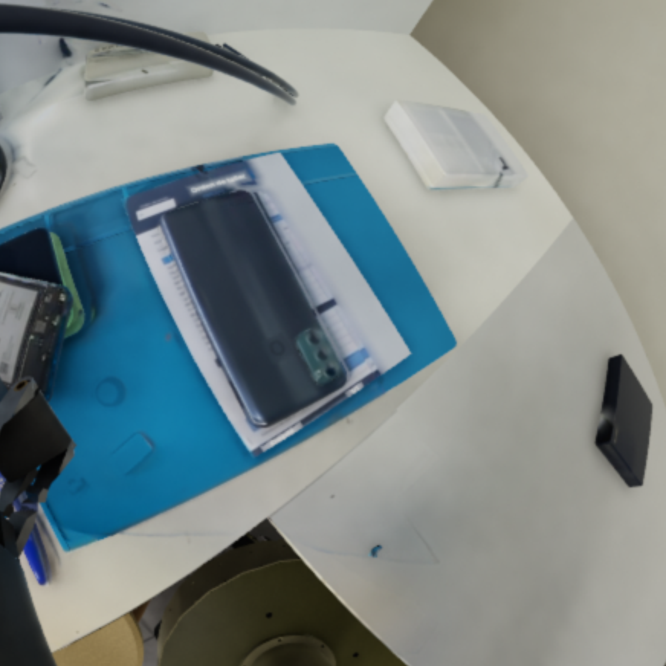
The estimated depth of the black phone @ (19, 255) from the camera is 17.4 cm.
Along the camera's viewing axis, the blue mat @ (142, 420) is 20.1 cm out.
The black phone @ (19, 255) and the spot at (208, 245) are 13.6 cm apart.
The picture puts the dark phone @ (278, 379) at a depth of 23.5 cm.
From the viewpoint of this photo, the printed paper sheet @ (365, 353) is 27.4 cm away.
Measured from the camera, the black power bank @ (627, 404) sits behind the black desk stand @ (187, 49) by 30.9 cm.
